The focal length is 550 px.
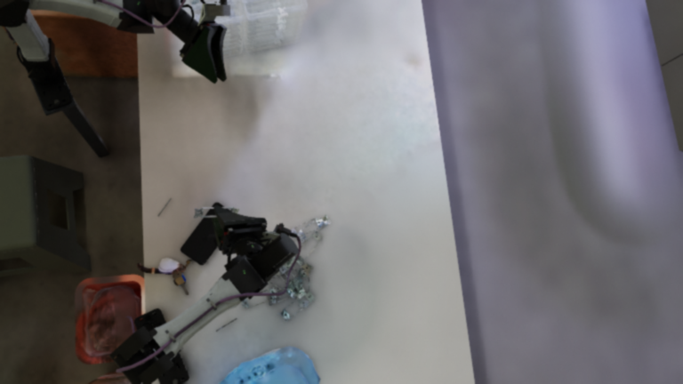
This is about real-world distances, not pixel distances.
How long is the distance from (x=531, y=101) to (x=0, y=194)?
7.322ft

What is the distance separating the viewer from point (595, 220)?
260.2 cm

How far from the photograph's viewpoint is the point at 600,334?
97.79 inches

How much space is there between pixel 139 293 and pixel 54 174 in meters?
0.546

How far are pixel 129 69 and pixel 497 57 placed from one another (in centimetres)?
168.2

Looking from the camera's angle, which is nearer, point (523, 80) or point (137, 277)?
point (137, 277)

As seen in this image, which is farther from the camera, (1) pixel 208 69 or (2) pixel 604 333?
(2) pixel 604 333

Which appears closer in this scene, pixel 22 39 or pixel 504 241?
pixel 22 39

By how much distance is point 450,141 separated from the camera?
2.534 metres

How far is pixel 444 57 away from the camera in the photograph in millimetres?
2621

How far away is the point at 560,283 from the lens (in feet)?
8.193

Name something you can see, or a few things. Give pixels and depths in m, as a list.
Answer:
- seat [41, 242]: 1.703 m

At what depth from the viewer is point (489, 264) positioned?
2.446 metres

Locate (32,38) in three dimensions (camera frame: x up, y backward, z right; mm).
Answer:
(351, -1263, -707)

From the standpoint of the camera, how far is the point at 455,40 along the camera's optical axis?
8.706 feet

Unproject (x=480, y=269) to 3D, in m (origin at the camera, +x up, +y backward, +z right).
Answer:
(-0.342, -2.432, 0.613)

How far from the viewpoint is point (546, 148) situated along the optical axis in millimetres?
2631

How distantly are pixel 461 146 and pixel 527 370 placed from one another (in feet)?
3.356
